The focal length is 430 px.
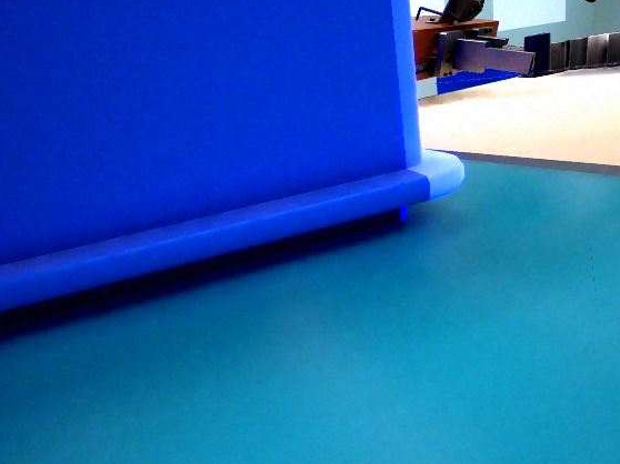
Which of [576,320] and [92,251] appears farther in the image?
[92,251]

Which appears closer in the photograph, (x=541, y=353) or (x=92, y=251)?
(x=541, y=353)

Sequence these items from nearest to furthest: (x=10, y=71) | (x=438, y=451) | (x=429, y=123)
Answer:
(x=438, y=451) → (x=10, y=71) → (x=429, y=123)

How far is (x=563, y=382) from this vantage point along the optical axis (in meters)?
0.061

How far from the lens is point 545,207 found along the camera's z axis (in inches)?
4.90

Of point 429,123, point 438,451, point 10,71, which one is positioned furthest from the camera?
point 429,123

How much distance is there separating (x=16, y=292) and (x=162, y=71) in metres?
0.056

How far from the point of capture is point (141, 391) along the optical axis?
0.074 m

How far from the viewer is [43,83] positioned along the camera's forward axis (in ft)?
0.288

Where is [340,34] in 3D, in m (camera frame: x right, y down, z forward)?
(0.007, -0.048, 0.104)

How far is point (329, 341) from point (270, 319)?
0.63 inches

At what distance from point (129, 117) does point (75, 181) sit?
0.019 metres

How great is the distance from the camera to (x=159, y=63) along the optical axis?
9.3 centimetres

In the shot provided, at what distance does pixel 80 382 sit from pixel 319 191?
67 millimetres

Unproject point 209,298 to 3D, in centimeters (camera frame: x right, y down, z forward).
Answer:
(-2.4, 1.6, 10.3)

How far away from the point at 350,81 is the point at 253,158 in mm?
31

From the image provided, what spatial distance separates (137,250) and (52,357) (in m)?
0.027

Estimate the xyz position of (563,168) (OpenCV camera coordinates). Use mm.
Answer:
(90, -23, 154)

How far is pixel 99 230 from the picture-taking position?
0.326 feet

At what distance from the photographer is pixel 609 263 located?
3.53 inches

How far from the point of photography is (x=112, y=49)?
0.090 meters

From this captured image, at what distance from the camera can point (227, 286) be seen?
4.24 inches
